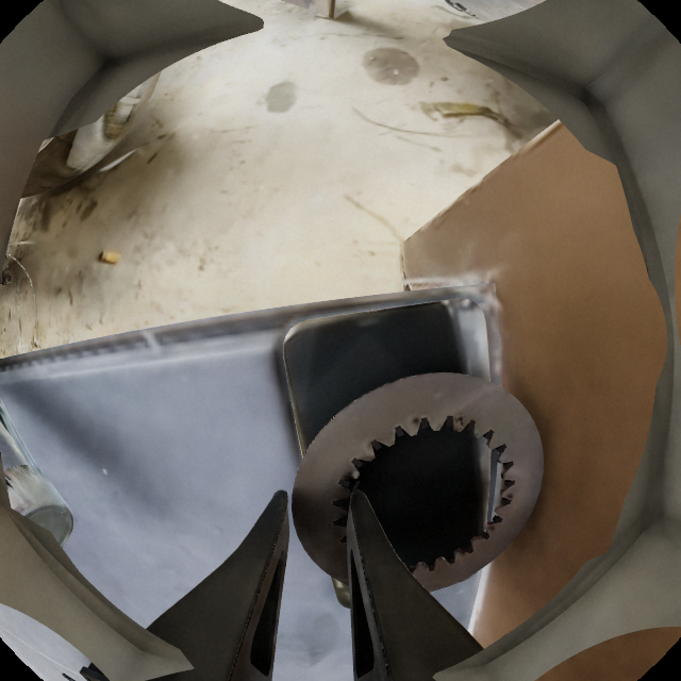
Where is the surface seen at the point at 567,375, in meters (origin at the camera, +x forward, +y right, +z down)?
(0.086, 0.077, 0.012)

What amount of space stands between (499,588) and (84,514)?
24.3cm

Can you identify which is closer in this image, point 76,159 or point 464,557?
point 464,557

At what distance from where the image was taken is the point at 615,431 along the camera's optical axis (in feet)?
0.20

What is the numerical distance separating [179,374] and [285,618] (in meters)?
0.16

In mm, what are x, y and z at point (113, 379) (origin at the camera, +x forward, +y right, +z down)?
(122, -110, 19)

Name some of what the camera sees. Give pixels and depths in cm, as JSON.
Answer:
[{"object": "clutch plate", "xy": [432, 405], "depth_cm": 9.4}]

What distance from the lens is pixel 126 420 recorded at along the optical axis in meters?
0.12

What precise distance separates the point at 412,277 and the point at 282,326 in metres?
0.17

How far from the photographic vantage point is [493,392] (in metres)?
0.10

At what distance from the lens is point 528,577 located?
3.66 inches

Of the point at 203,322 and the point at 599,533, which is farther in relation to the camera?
the point at 203,322

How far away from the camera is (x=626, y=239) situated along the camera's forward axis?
0.06 meters

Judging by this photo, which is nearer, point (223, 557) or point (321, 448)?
point (321, 448)

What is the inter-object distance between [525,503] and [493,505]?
0.144 feet

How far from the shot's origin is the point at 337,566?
0.10 m

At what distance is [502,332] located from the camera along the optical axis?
0.13 meters

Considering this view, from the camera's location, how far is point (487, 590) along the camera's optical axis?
0.13 meters
